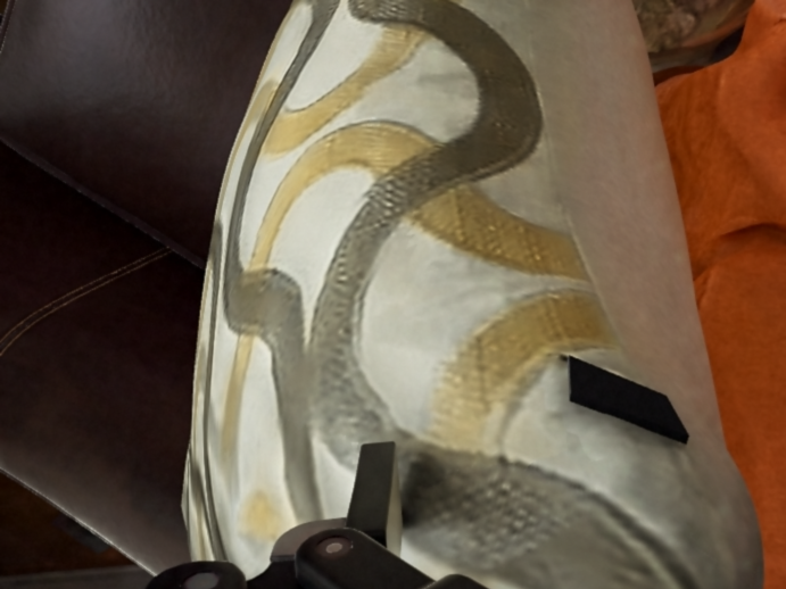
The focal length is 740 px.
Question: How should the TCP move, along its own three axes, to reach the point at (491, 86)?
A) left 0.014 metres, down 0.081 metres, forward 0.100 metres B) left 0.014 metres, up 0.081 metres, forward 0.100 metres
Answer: B) left 0.014 metres, up 0.081 metres, forward 0.100 metres

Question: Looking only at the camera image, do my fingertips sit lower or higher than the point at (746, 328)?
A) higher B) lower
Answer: B) lower

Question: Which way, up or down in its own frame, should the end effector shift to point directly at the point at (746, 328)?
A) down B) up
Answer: A) down

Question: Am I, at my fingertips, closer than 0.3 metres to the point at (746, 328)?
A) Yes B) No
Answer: A) Yes

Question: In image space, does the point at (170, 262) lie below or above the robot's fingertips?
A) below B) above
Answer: B) above

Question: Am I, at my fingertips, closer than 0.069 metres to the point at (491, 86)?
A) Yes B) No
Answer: B) No

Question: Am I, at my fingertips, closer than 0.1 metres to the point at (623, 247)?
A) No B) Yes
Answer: B) Yes

